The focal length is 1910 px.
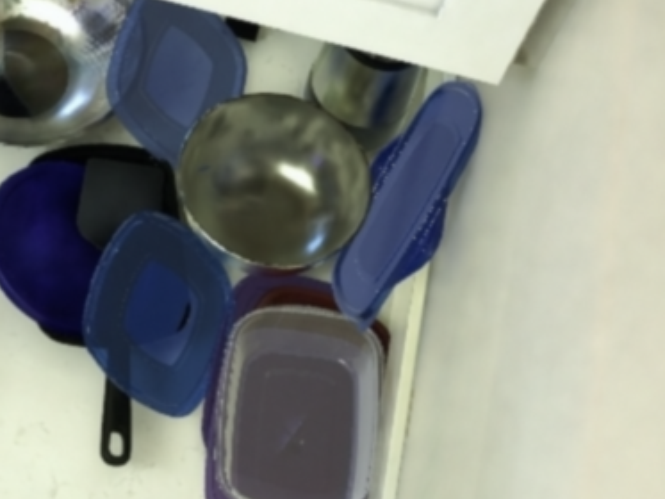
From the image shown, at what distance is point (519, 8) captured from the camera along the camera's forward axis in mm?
1459

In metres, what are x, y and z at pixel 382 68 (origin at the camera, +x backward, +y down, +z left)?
(-1.898, -0.180, -0.050)

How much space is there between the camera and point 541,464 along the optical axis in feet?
4.11

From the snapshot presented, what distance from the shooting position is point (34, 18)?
79.85 inches

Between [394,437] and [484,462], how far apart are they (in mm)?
370

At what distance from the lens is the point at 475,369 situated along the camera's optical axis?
1.54 m

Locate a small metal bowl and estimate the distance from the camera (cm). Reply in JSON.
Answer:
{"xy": [254, 218], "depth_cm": 198.5}

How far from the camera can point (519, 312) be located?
1424mm

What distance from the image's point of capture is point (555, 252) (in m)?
1.35

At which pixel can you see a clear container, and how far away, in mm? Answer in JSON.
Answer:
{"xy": [328, 389], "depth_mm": 1888}

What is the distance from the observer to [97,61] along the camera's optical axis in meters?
2.01

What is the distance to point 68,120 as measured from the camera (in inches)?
77.63

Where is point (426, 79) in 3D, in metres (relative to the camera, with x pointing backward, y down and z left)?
(-2.099, -0.187, -0.104)

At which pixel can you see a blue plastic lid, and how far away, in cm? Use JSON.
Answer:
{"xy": [143, 346], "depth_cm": 182.6}

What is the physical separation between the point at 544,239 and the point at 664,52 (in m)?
0.25

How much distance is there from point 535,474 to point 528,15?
38.7cm
